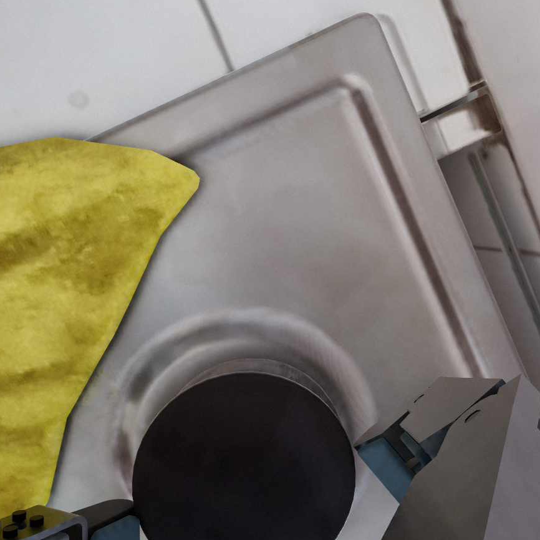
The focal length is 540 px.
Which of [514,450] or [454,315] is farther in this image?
[454,315]

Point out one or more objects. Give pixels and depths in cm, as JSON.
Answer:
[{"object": "black burner cap", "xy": [255, 444], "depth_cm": 17.7}]

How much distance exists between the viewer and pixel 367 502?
23.3 centimetres

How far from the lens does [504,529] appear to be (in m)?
0.065

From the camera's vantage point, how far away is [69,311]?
20.7 centimetres

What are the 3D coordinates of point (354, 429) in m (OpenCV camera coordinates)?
(0.035, 0.066, 0.222)

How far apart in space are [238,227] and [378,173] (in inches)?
2.37

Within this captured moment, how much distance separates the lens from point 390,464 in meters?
0.167

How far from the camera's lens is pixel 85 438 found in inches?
8.64

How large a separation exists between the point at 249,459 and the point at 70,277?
9.6cm

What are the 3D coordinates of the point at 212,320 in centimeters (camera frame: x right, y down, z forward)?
(-2.3, 2.0, 21.8)

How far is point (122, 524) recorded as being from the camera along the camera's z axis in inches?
6.60

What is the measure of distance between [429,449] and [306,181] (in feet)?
0.411

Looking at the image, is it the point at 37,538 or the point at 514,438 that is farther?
the point at 37,538

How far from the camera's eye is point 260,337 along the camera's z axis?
215 mm

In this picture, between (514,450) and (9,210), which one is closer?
(514,450)

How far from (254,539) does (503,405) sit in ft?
0.377

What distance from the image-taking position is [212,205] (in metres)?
0.215
